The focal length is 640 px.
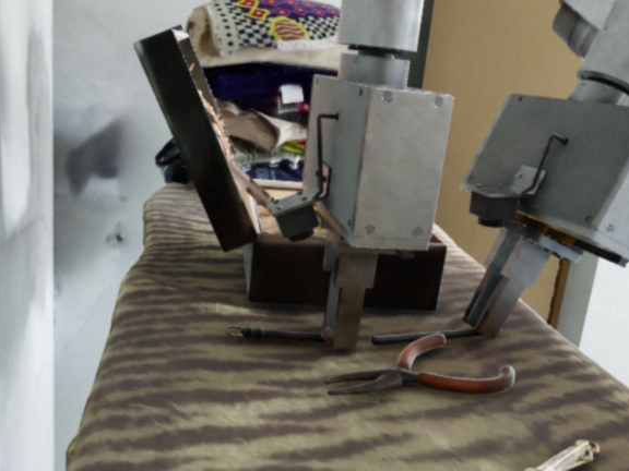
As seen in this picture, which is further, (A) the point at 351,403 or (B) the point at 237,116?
(B) the point at 237,116

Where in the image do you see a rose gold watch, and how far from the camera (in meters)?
(261, 335), 0.421 meters

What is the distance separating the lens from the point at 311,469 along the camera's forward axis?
11.60 inches

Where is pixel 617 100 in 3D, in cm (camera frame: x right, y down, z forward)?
(19.7, -8.8, 42.0)

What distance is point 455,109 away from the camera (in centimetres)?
191.3

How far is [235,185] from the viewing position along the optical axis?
1.476 feet

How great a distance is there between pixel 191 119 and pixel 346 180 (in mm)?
136

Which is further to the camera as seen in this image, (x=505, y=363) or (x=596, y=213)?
(x=505, y=363)

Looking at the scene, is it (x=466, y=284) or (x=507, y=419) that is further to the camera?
(x=466, y=284)

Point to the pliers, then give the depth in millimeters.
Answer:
[396,374], 381 millimeters

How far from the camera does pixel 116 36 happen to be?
3.633ft

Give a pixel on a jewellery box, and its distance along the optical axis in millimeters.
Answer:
(220,191), 449 millimeters

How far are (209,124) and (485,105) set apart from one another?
4.969 feet

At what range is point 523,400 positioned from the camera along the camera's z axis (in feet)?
1.249

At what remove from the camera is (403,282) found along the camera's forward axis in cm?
49.5

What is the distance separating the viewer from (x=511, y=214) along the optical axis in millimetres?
428

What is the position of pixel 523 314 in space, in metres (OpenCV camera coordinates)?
(0.167, 0.063, 0.515)

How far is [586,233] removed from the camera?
37.8 centimetres

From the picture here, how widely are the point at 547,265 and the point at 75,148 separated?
1.178 metres

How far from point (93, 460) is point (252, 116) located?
1.999 feet
